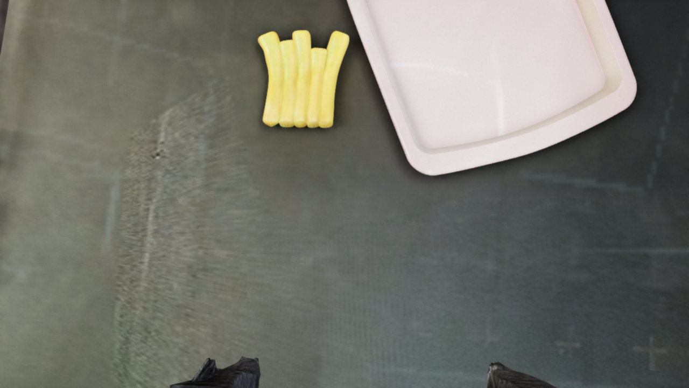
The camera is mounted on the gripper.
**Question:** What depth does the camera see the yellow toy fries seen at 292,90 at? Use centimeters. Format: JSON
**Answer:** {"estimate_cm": 29.0}

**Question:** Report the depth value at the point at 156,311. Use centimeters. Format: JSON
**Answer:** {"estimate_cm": 28.9}

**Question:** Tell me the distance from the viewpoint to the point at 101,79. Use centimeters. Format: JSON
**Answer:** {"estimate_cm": 30.4}

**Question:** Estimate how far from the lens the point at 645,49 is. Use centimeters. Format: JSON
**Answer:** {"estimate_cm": 30.6}

